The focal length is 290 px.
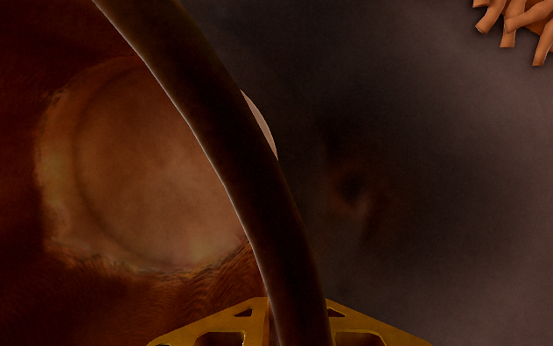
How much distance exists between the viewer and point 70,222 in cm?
26.9

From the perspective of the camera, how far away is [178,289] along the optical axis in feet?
0.868

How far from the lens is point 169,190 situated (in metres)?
0.286

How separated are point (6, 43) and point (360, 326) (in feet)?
0.742

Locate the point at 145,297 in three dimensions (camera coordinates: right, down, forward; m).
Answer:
(-0.116, 0.110, 0.255)

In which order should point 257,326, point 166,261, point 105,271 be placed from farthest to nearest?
point 166,261 → point 105,271 → point 257,326

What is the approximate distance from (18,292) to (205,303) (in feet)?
0.437

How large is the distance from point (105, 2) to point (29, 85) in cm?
22.6

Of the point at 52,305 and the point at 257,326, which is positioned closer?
the point at 257,326

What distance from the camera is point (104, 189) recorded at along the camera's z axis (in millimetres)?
291

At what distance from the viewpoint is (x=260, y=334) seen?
0.220 ft

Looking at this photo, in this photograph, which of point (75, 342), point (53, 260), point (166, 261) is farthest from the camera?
point (166, 261)

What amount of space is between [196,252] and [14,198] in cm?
15.6

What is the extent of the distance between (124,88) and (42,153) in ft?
0.289

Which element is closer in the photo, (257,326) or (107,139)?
(257,326)

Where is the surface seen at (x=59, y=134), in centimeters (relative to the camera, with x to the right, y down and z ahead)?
(-19.4, -3.4, 25.7)

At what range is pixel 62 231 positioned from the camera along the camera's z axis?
0.851 ft

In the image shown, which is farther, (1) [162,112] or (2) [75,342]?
(1) [162,112]

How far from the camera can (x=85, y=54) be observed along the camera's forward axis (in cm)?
20.6

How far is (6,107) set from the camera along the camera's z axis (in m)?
0.203

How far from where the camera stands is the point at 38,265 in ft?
0.756

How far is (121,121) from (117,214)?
95mm

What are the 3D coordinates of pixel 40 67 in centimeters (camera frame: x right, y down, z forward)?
(-16.1, -7.2, 19.7)
